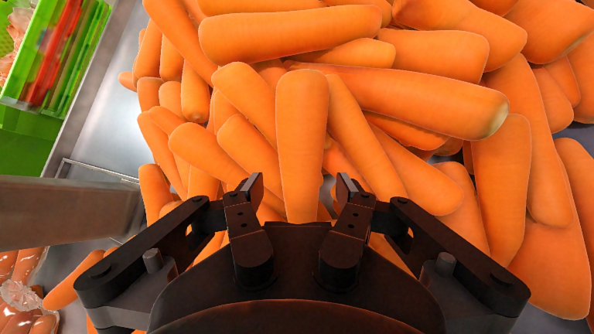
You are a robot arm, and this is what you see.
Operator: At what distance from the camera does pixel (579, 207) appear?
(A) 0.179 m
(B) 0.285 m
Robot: A
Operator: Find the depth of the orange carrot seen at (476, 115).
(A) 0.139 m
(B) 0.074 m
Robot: A
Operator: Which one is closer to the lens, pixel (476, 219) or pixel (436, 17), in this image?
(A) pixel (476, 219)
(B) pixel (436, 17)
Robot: B
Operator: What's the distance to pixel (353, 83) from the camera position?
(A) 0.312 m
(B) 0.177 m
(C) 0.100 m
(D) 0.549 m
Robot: B
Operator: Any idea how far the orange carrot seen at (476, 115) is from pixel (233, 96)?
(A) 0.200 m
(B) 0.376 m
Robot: A
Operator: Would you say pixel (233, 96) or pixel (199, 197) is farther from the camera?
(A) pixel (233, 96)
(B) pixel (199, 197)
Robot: A
